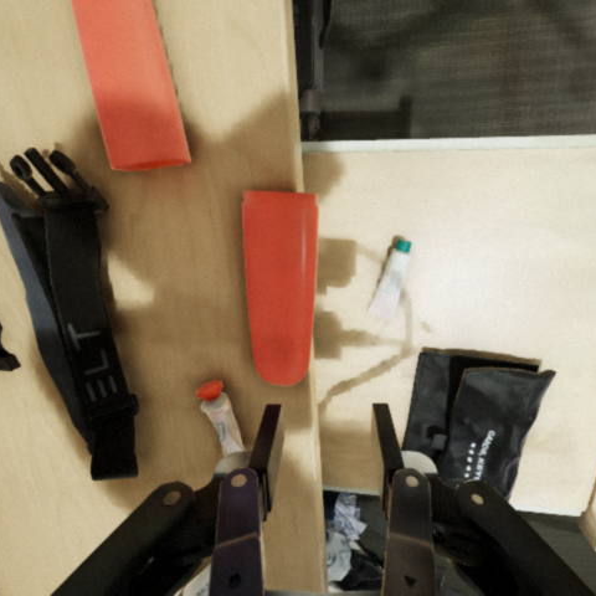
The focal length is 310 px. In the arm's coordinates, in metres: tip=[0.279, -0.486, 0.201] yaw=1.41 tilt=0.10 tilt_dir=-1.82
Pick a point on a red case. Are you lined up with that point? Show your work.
Red case: at (281, 271)
Where the gripper would land: (344, 317)
Gap right in the image ≈ -0.032 m
Gap up in the image ≈ 0.062 m
Image right, in the arm's axes = (cos(yaw), sin(yaw)) = (cos(1.41), sin(1.41)) = (0.160, 0.987)
Image up, in the arm's axes = (-sin(yaw), cos(yaw)) = (-0.987, 0.160)
Move = gap right × image right + gap up × image up = -0.032 × (0.160, 0.987) + 0.062 × (-0.987, 0.160) = (-0.066, -0.022) m
Target = tip + move = (0.279, -0.486) + (-0.066, -0.022) = (0.213, -0.508) m
Distance to move = √((-0.066)² + (-0.022)²) = 0.070 m
Lined up (within 0.02 m)? 0.070 ≥ 0.02, so no
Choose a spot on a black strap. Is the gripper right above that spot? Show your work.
Black strap: at (76, 289)
Where the gripper would land: (344, 317)
Gap right in the image ≈ -0.160 m
Gap up in the image ≈ 0.047 m
Image right, in the arm's axes = (cos(yaw), sin(yaw)) = (cos(1.41), sin(1.41)) = (0.160, 0.987)
Image up, in the arm's axes = (-sin(yaw), cos(yaw)) = (-0.987, 0.160)
Move = gap right × image right + gap up × image up = -0.160 × (0.160, 0.987) + 0.047 × (-0.987, 0.160) = (-0.072, -0.150) m
Target = tip + move = (0.279, -0.486) + (-0.072, -0.150) = (0.207, -0.636) m
Distance to move = √((-0.072)² + (-0.150)²) = 0.166 m
Lined up (within 0.02 m)? 0.166 ≥ 0.02, so no
